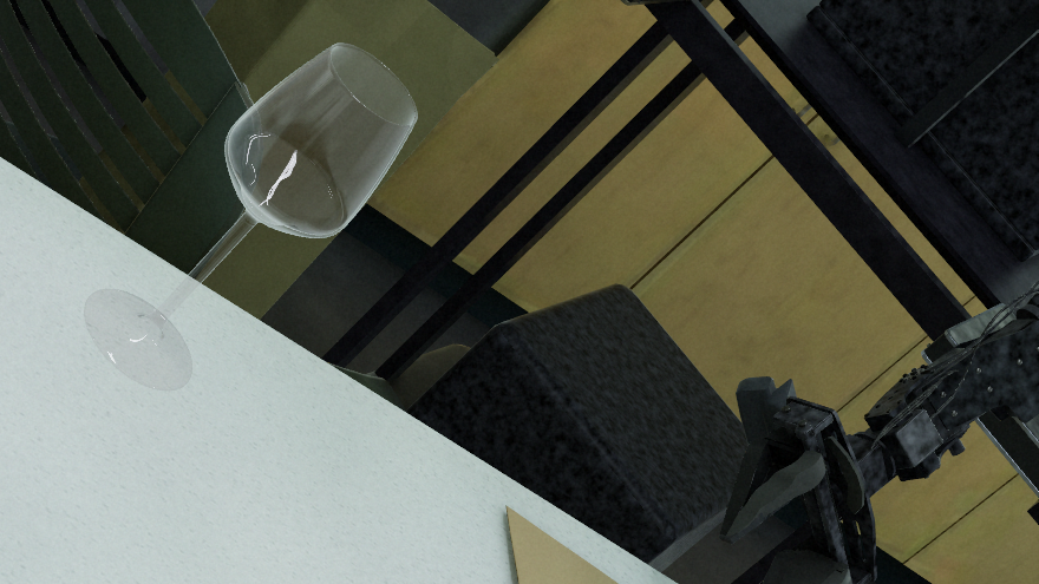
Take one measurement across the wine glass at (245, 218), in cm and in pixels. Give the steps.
Physical size ≈ 23.5 cm
Edges: (106, 358), (393, 72)
Apparent size = √((393 − 106)² + (358 − 72)²) = 405 px
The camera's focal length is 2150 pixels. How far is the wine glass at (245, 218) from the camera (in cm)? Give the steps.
Depth = focal length × physical size / apparent size = 2150 × 23.5 / 405 = 124.8 cm
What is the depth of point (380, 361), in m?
3.37
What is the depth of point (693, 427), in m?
2.76
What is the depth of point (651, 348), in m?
2.83
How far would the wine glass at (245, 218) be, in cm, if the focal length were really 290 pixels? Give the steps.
Depth = focal length × physical size / apparent size = 290 × 23.5 / 405 = 16.8 cm
